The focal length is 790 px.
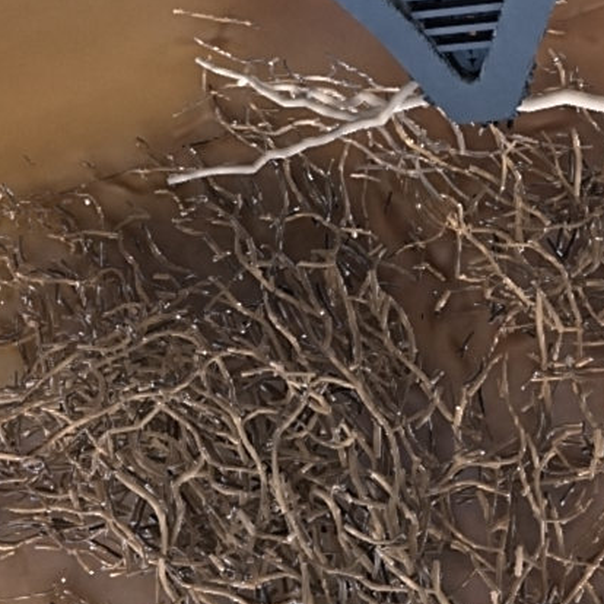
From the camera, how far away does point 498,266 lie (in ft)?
1.487

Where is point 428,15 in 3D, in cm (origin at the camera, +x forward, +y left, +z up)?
(16.4, -2.7, 6.2)

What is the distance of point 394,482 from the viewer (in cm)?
41.8

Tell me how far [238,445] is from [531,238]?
202mm

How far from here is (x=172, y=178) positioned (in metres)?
0.187

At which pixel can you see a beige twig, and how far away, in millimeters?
[368,117], 196 millimeters

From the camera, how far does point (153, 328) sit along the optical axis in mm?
481

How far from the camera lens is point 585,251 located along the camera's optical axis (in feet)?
1.501

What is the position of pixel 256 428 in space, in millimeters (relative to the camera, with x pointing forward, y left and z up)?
(447, 24, -66)

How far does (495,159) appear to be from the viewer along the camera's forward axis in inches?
19.85

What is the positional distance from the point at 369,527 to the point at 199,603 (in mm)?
96

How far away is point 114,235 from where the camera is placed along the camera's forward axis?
52.8 cm

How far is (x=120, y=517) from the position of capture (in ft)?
1.635
